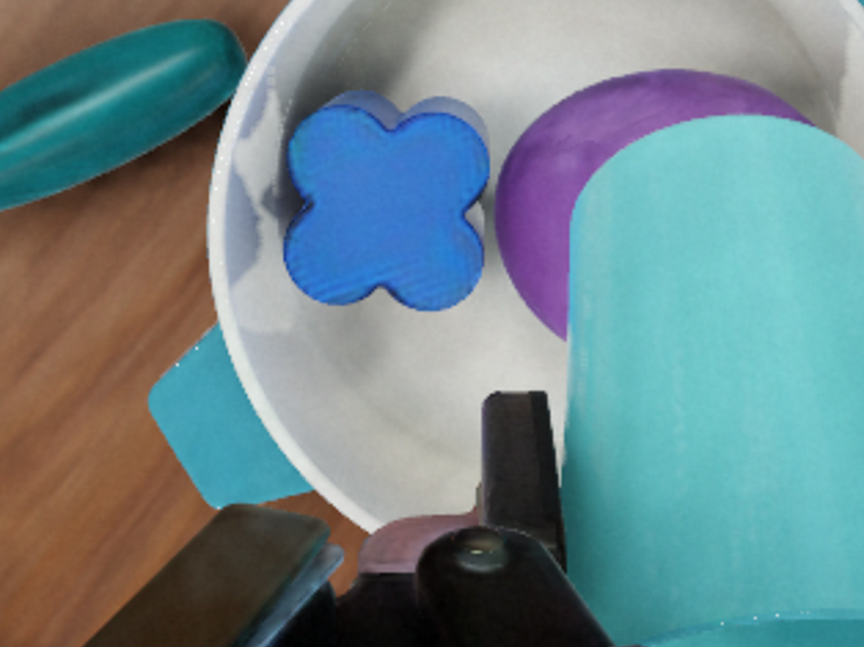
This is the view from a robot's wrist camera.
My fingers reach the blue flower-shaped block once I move 2 inches to the left, 0 inches up and 4 inches forward.
